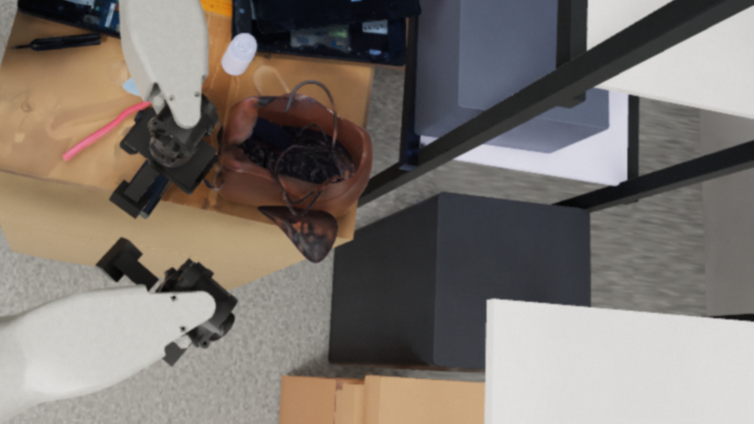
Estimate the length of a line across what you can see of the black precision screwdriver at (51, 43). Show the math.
Real size ≈ 13.0 cm
Edge pixels: (8, 48), (101, 38)
Size in the image = sqrt((101 - 8)^2 + (48 - 38)^2) = 94 px
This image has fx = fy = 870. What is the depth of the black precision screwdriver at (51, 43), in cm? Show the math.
Distance from the camera = focal length * real size / size in the image = 870 * 13.0 / 94 = 120.3 cm
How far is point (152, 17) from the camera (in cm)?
98.9
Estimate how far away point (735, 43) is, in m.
1.322
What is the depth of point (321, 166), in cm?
132.0
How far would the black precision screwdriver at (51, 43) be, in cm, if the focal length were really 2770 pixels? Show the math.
Distance from the camera = focal length * real size / size in the image = 2770 * 13.0 / 94 = 383.1 cm
